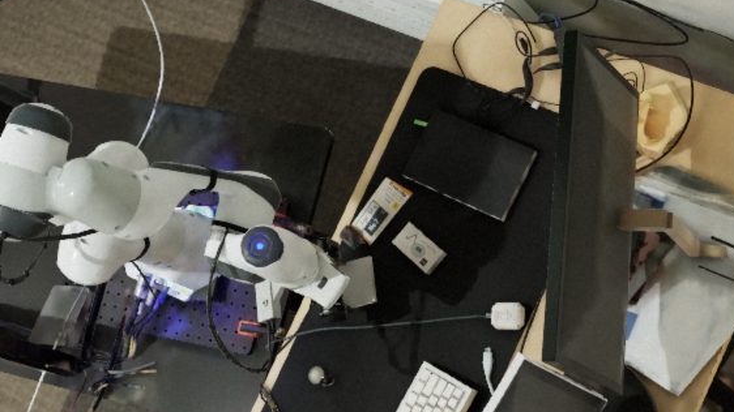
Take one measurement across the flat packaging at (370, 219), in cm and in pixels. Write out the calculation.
Physical span: about 14.7 cm
Endpoints: (348, 246), (400, 185)
Span in the image = sqrt((400 - 348)^2 + (246 - 185)^2) = 80 px
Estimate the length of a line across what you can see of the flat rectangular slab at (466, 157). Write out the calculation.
Physical span: about 13.9 cm
Endpoints: (449, 197), (480, 127)
Span in the image = sqrt((480 - 449)^2 + (197 - 127)^2) = 77 px
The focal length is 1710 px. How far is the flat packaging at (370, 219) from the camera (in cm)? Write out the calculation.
Depth = focal length * physical span / span in the image = 1710 * 14.7 / 80 = 314.2 cm
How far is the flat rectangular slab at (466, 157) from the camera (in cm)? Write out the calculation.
Depth = focal length * physical span / span in the image = 1710 * 13.9 / 77 = 308.7 cm
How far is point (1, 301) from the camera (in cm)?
346.9
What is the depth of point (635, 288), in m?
2.868
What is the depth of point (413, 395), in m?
3.001
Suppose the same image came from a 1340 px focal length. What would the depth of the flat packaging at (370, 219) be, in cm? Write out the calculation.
Depth = focal length * physical span / span in the image = 1340 * 14.7 / 80 = 246.2 cm
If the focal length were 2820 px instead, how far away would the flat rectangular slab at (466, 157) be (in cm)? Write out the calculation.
Depth = focal length * physical span / span in the image = 2820 * 13.9 / 77 = 509.1 cm
